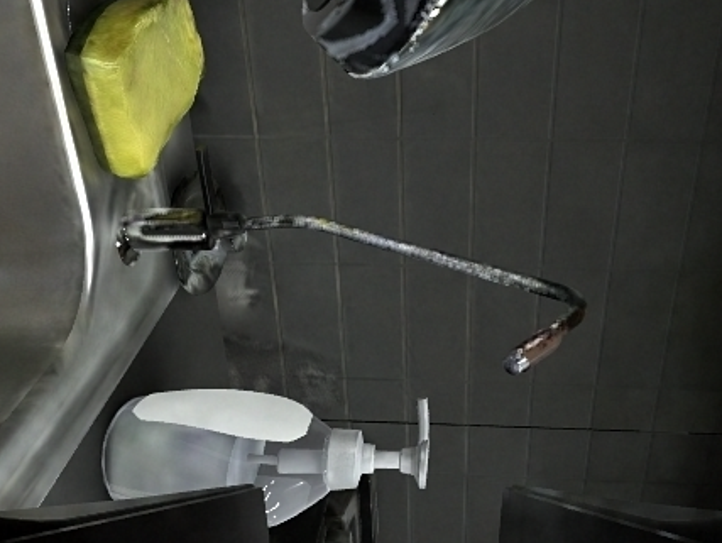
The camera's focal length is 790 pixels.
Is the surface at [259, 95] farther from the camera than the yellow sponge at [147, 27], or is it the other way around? the surface at [259, 95]
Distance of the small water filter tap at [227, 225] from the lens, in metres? 0.419 metres
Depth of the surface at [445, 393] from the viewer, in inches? 24.3 inches
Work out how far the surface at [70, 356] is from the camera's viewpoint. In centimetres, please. 37.3 centimetres
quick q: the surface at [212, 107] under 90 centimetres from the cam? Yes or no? yes
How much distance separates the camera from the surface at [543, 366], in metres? 0.594 metres
